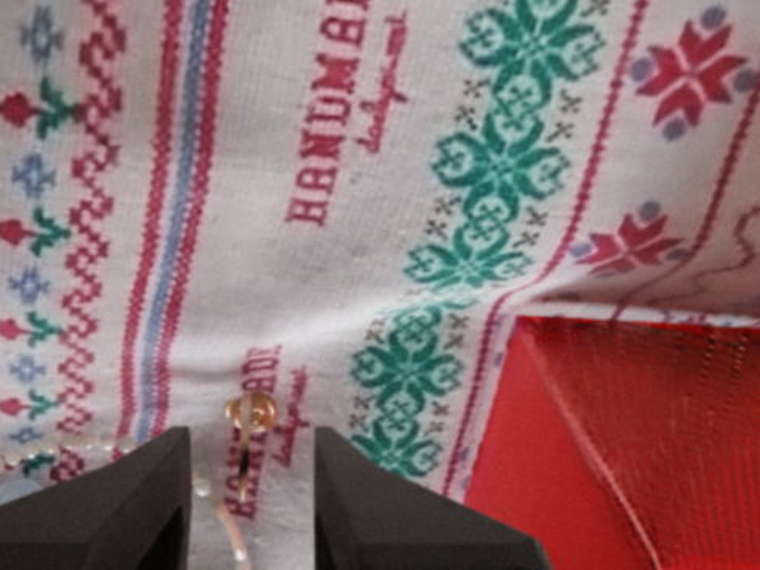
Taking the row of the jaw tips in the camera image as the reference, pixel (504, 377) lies above it.
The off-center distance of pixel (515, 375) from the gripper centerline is 2 inches right.
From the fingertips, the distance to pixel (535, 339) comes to 2 inches.
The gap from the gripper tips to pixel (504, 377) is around 2 inches.
